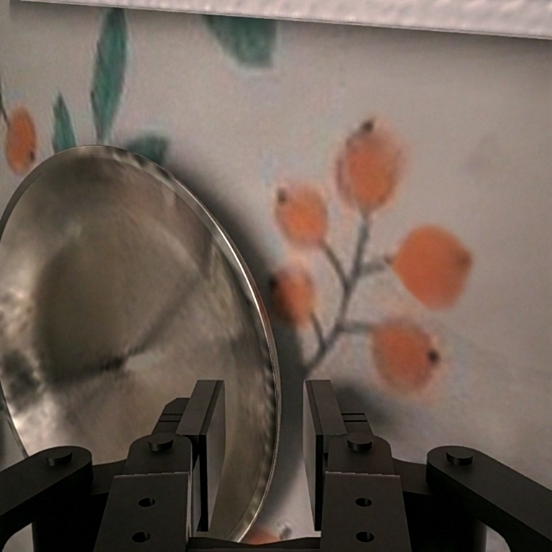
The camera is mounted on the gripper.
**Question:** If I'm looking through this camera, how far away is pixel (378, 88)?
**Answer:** ~15.8 cm

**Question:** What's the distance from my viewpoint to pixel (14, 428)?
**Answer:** ~25.9 cm

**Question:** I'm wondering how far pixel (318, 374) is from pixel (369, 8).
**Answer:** ~9.6 cm

